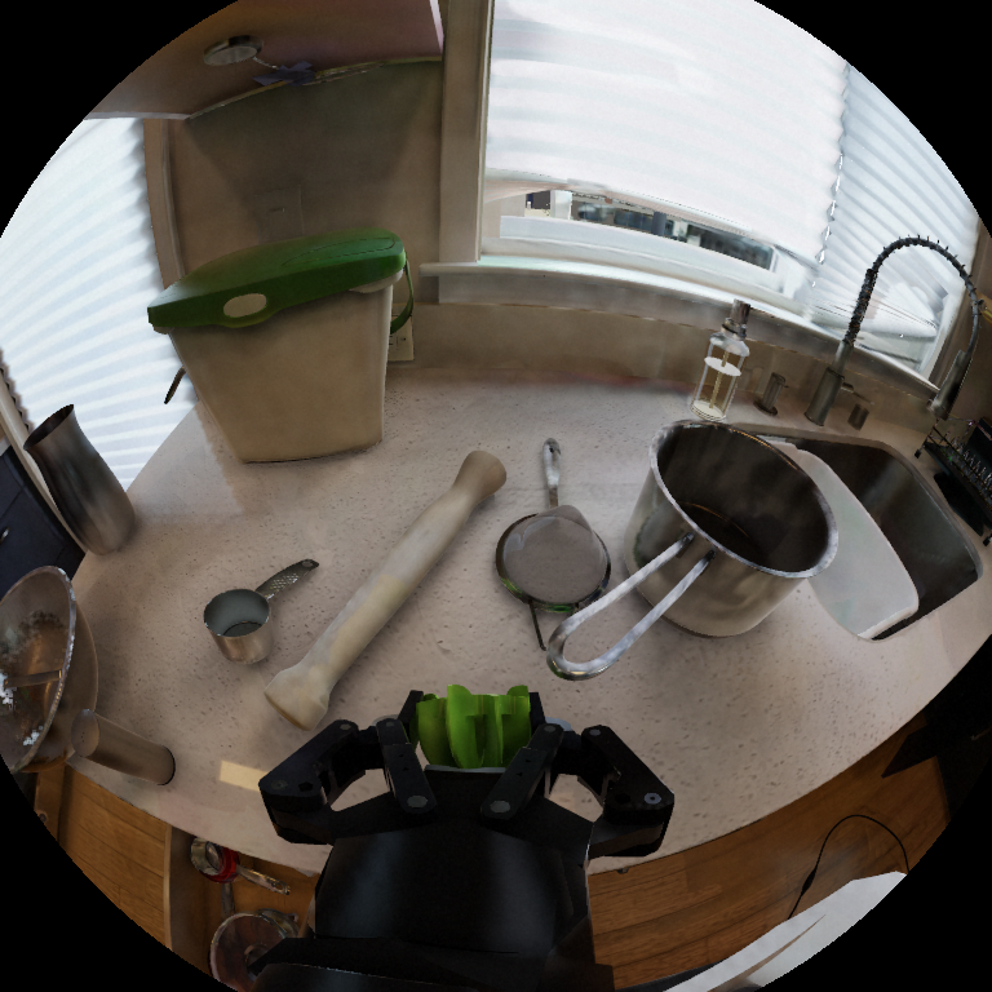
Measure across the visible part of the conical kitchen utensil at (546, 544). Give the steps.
Real size ≈ 8.3 cm
Opposite edges: (496, 568), (590, 524)
Apparent size = sqrt((590 - 496)^2 + (568 - 524)^2) = 104 px
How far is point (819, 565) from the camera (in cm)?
19.4
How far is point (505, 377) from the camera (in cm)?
56.8
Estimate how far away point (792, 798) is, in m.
0.160
